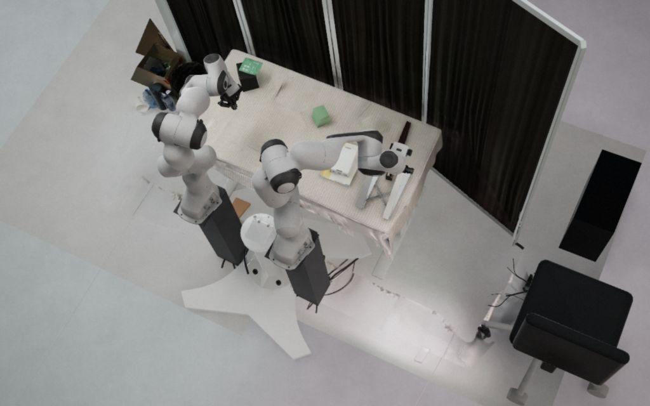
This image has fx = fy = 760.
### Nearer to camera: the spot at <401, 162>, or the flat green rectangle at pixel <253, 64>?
The spot at <401, 162>

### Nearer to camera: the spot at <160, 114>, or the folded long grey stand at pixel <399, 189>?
The spot at <160, 114>

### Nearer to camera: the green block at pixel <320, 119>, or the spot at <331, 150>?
The spot at <331, 150>

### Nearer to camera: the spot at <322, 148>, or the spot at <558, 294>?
The spot at <322, 148>

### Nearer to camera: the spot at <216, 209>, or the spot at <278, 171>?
The spot at <278, 171>

